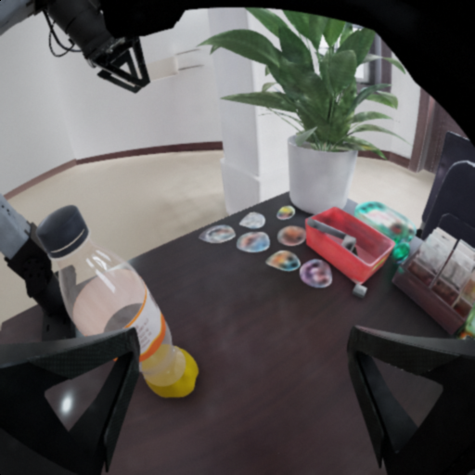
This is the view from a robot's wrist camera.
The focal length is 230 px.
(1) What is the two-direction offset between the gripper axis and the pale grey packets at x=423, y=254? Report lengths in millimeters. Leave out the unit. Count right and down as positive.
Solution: 292, 14
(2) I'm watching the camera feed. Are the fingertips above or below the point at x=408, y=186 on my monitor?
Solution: below
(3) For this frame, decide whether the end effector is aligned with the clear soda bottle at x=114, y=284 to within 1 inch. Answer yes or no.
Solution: no
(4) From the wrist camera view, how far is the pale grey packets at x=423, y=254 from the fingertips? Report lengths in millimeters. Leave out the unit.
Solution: 350
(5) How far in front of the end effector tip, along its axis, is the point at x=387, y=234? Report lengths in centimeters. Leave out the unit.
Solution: 26.5
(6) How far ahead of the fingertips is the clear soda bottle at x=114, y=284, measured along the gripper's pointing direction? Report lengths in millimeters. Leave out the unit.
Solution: 32
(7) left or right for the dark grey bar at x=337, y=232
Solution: right
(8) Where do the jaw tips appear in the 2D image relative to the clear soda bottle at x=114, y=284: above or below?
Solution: below
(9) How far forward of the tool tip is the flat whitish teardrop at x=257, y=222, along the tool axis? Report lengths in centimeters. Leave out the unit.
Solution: 40.5
